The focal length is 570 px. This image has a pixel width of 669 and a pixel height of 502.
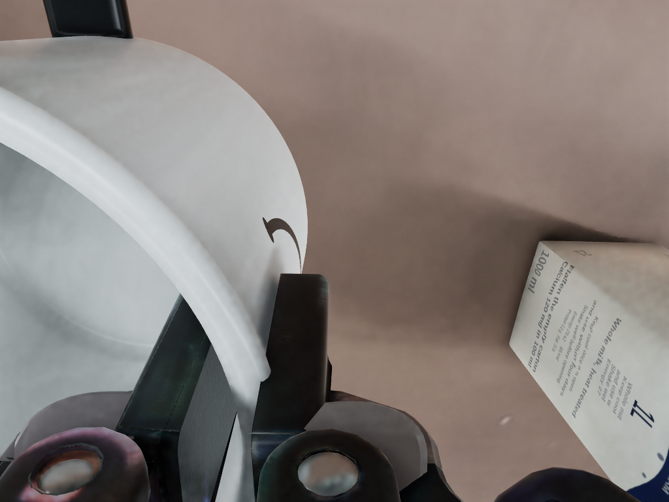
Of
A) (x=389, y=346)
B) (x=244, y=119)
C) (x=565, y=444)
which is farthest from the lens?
(x=565, y=444)

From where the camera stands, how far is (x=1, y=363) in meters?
0.14

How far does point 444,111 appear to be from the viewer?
26.9 centimetres

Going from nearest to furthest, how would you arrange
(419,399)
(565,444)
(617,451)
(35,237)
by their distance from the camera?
(35,237) < (617,451) < (419,399) < (565,444)

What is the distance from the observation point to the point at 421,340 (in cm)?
32.9

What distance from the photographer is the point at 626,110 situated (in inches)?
11.19

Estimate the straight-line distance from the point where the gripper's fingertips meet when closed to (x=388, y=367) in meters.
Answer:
0.25

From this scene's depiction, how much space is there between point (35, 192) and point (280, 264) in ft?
0.28

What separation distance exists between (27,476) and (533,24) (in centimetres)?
26.8

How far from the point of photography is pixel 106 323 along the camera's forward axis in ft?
0.53

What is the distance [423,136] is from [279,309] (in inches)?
8.31

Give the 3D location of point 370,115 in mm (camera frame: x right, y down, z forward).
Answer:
(17, -63, 264)

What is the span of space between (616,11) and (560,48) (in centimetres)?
2.9

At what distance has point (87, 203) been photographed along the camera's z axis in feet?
0.48

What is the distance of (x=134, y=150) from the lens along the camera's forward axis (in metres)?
0.07

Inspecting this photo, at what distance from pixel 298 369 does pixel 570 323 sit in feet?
0.82

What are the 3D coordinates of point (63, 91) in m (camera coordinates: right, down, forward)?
(-0.033, -0.019, 0.069)

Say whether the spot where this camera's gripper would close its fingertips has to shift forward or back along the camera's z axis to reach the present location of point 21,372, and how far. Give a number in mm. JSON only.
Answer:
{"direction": "forward", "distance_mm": 46}

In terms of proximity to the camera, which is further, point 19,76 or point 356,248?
point 356,248

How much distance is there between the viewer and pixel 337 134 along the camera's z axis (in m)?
0.27

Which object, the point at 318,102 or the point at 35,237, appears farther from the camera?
the point at 318,102

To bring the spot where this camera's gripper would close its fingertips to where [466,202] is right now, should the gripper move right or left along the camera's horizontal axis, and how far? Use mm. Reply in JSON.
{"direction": "right", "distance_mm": 78}

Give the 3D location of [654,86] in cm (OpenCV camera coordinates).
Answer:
(15.7, -8.1, 28.1)

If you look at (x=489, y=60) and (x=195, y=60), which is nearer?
(x=195, y=60)

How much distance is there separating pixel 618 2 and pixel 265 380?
27.0 centimetres

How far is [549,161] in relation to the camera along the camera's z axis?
29.0cm

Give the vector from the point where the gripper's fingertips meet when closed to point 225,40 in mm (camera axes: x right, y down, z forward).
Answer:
(-35, -102, 145)
